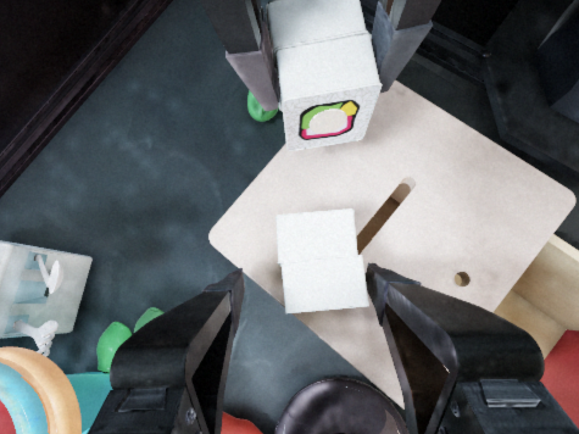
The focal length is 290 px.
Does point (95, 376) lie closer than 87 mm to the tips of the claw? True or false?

False

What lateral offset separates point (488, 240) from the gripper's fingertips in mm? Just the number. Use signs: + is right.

101

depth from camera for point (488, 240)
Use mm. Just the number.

157

